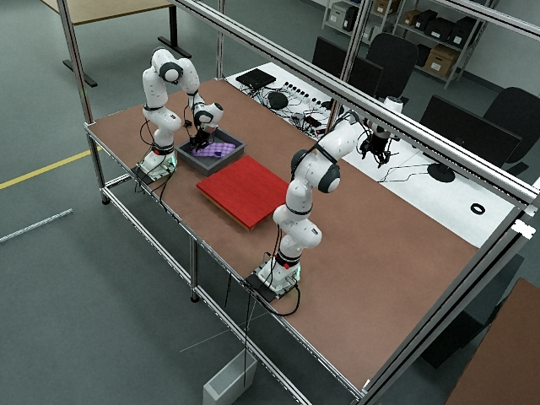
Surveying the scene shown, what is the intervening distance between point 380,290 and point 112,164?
8.557 ft

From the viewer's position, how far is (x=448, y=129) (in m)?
2.633

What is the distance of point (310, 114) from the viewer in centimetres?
311.4

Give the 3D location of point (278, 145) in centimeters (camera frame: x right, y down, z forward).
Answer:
(6.3, -40.3, 278.2)

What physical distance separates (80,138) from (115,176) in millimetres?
648

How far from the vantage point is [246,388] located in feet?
7.619

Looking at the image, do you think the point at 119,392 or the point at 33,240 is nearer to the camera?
the point at 119,392

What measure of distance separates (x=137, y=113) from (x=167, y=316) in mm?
1441

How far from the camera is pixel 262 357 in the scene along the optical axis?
7.551ft

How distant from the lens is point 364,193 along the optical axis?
2.544 m

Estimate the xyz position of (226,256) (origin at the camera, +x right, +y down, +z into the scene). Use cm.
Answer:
(-22.7, 28.4, 205.5)

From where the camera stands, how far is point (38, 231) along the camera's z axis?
2922 mm

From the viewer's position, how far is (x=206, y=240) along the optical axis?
6.927ft

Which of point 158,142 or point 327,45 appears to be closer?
point 158,142

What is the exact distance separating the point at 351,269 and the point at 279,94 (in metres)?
1.712

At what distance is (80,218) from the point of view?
306.0cm

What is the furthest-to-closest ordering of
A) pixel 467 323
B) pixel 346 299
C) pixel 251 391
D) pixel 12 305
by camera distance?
pixel 12 305
pixel 251 391
pixel 467 323
pixel 346 299
